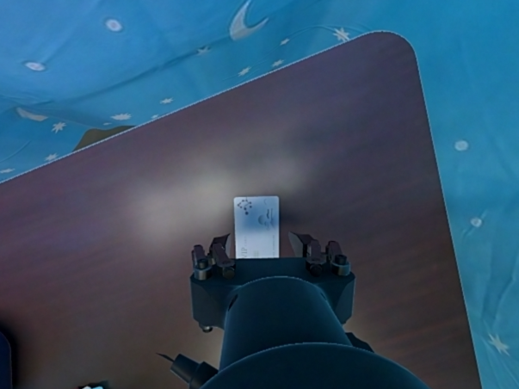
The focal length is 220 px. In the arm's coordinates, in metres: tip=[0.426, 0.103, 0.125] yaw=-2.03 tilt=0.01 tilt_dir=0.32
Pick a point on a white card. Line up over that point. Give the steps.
White card: pixel (250, 226)
Where the gripper would land: (258, 227)
Error right in the picture ≈ -0.010 m
Error up in the picture ≈ 0.002 m
Picture right, in the arm's axes = (cos(yaw), sin(yaw)) = (cos(-2.03), sin(-2.03)) = (-0.443, -0.896)
Picture up, in the arm's axes = (-sin(yaw), cos(yaw)) = (0.896, -0.443)
Move = error right × picture right + error up × picture up = -0.010 × (-0.443, -0.896) + 0.002 × (0.896, -0.443) = (0.006, 0.008) m
Target = tip + move = (0.426, 0.103) + (0.006, 0.008) = (0.432, 0.111) m
Length of the move = √(0.006² + 0.008²) = 0.010 m
Lined up before moving (within 0.02 m)? 0.010 < 0.02, so yes
